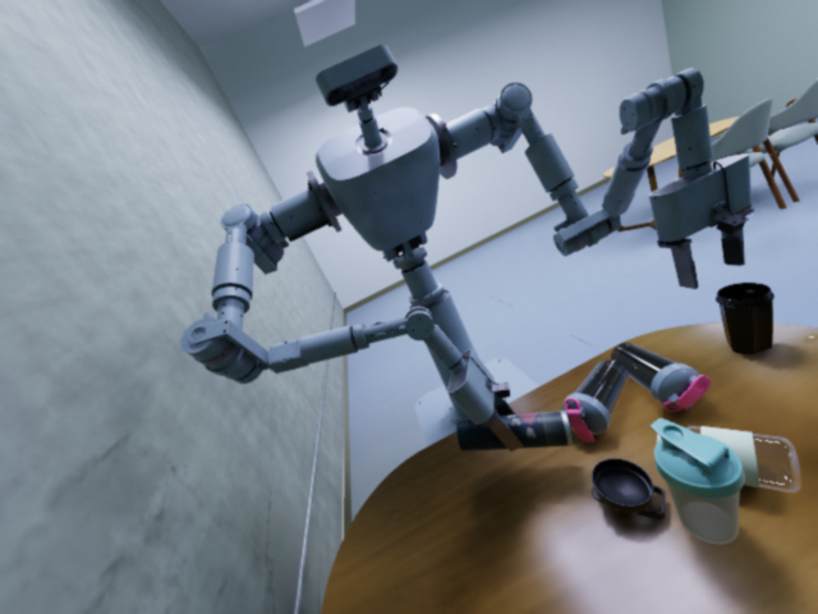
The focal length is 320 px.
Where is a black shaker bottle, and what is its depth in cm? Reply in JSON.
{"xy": [757, 321], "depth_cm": 68.0}
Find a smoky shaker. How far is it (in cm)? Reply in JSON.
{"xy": [633, 360], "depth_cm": 74.8}
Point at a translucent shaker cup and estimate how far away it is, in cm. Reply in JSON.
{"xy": [716, 512], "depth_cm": 43.5}
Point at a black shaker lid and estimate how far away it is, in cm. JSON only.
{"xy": [629, 477], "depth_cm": 57.3}
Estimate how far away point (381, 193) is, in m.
0.793
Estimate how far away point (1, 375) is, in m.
0.527
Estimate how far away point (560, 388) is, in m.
0.868
